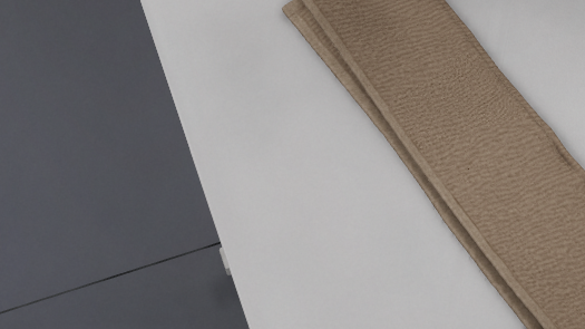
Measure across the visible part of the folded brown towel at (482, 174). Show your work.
Actual size ≈ 17.2 cm
Endpoints: (437, 212), (545, 123)
Apparent size = √((545 - 437)² + (212 - 123)²) = 140 px
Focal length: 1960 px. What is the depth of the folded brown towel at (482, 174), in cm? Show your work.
Depth = focal length × actual size / apparent size = 1960 × 17.2 / 140 = 240.8 cm
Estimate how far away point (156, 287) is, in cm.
320.5
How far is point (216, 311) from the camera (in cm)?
316.2
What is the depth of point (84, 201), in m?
3.325
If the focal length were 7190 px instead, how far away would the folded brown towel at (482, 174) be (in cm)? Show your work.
Depth = focal length × actual size / apparent size = 7190 × 17.2 / 140 = 883.3 cm
